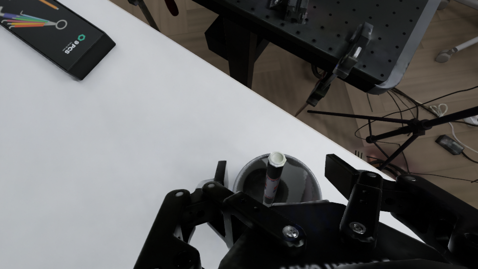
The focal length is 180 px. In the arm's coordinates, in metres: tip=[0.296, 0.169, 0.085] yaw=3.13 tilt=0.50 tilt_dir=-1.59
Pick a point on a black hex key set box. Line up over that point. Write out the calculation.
Black hex key set box: at (85, 53)
Spot straight below the gripper: (270, 162)
Error right in the picture ≈ -0.290 m
Error up in the picture ≈ 0.217 m
Picture right, in the arm's axes = (cos(yaw), sin(yaw)) = (cos(3.13), sin(3.13)) = (-1.000, 0.012)
Picture up, in the arm's axes = (-sin(yaw), cos(yaw)) = (-0.012, -1.000)
Move = error right * picture right + error up * picture up = -0.290 * (-1.000, 0.012) + 0.217 * (-0.012, -1.000) = (0.287, -0.220) m
Target = tip + move = (0.296, 0.169) + (0.287, -0.220) = (0.583, -0.051) m
Distance to move = sqrt(0.287^2 + (-0.220)^2) = 0.362 m
Lined up before moving (within 0.02 m)? 0.362 >= 0.02, so no
